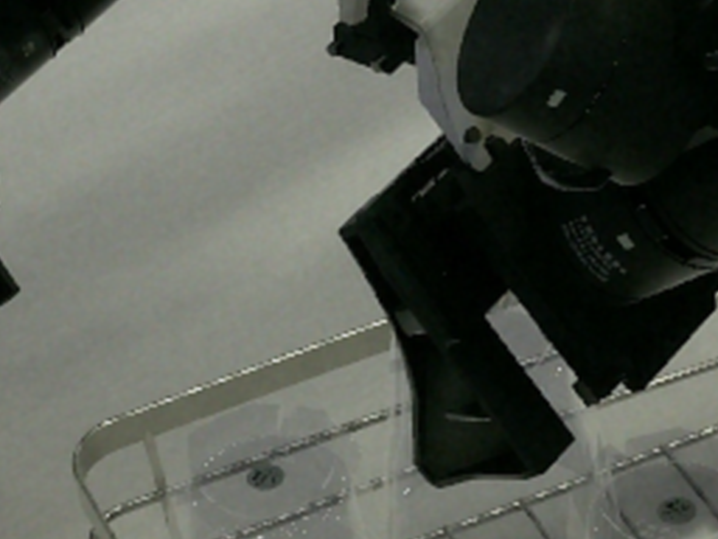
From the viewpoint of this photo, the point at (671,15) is 3.2 feet away.
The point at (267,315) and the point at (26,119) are 0.6 feet apart.
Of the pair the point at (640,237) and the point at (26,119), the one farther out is the point at (26,119).
